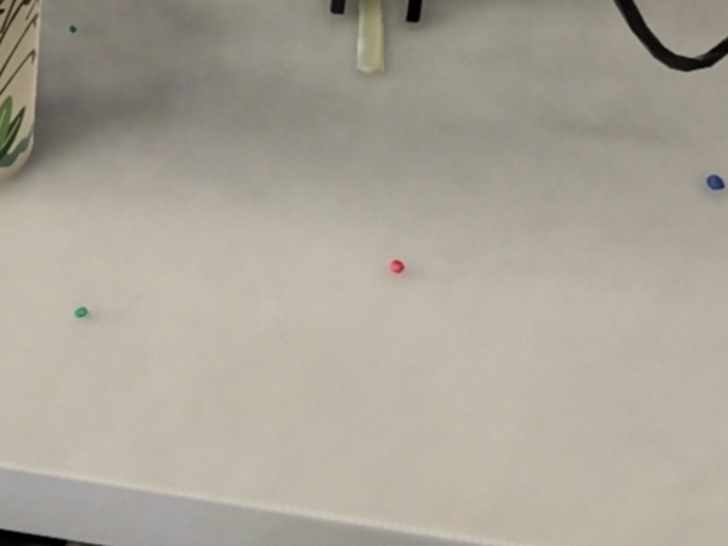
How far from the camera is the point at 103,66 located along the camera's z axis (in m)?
0.70

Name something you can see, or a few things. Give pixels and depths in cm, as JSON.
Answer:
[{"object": "beige knife", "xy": [368, 32], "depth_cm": 72.2}]

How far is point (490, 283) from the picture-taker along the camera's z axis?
2.083 ft

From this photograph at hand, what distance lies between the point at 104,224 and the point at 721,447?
0.824ft

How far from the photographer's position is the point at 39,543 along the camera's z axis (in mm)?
603

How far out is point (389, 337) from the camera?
61.2 cm

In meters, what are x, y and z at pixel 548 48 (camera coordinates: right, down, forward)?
(0.084, -0.102, 0.732)

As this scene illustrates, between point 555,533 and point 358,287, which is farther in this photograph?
point 358,287

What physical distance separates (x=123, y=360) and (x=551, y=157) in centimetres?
20.8

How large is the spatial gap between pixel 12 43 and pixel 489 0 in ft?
0.83

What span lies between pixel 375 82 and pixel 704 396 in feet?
0.67

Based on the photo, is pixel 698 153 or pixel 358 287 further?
pixel 698 153

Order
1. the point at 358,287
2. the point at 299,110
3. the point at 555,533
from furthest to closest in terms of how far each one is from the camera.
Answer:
1. the point at 299,110
2. the point at 358,287
3. the point at 555,533

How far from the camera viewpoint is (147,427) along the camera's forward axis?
0.57 metres

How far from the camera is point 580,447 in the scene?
587 mm

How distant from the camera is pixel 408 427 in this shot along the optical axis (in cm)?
58.6

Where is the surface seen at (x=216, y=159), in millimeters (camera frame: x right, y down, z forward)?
(-61, -47, 666)

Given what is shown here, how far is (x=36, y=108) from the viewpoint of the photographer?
2.218ft
